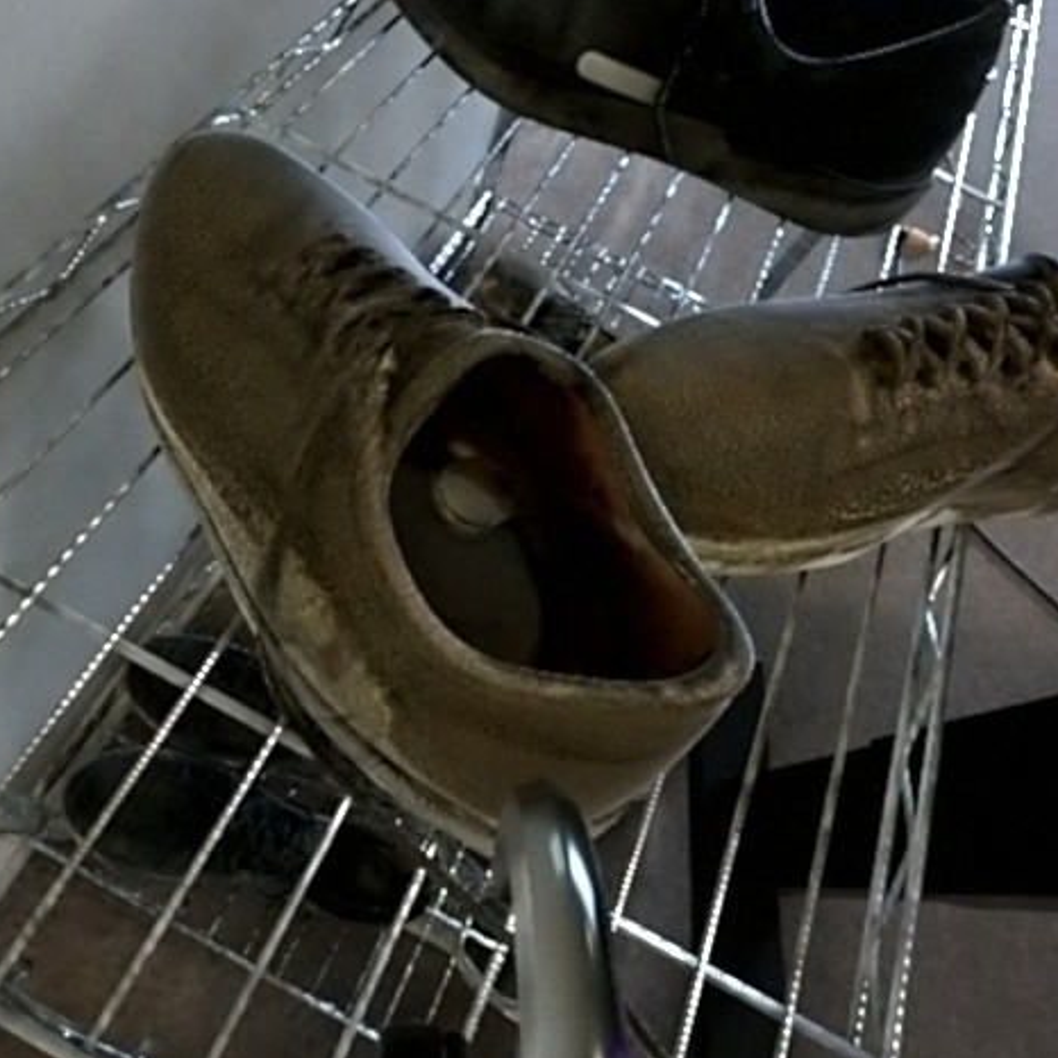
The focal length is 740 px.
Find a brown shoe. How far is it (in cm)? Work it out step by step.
Position in the image: (343, 412)
Edge pixels: (256, 635), (549, 343)
Span in the image = sqrt((549 - 256)^2 + (635 - 343)^2) = 414 px
Real span: about 11.8 cm
Depth = focal length * real span / span in the image = 740 * 11.8 / 414 = 21.1 cm
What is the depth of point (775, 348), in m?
0.256
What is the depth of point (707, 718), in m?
0.160
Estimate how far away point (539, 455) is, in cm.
24.5
